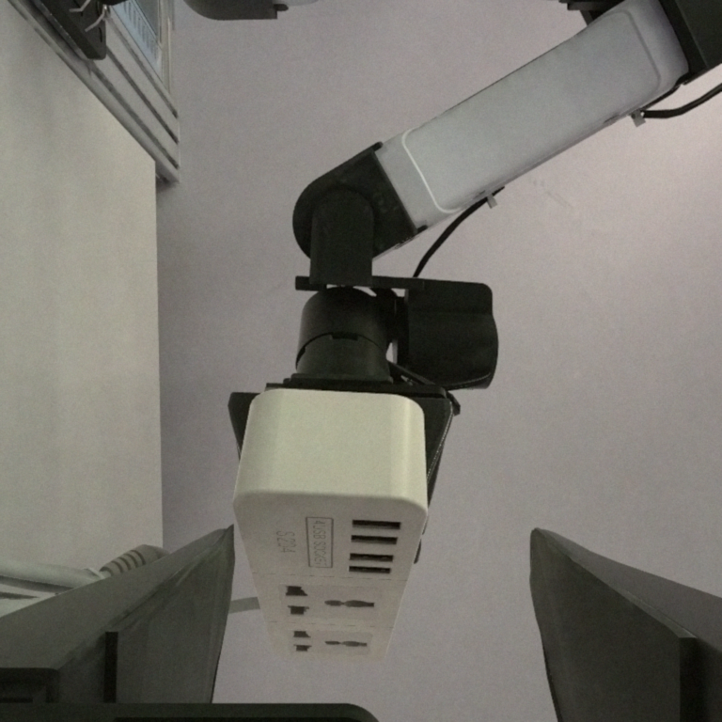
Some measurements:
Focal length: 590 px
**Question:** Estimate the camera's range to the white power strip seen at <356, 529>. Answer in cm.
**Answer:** 15.3 centimeters.

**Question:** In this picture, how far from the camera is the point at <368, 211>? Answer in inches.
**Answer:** 13.2 inches.

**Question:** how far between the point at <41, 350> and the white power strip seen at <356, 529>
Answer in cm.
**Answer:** 30.3 centimeters.

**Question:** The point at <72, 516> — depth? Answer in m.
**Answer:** 0.403 meters.

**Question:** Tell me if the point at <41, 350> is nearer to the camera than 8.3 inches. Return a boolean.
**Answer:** False

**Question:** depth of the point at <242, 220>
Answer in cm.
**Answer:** 67.2 centimeters.

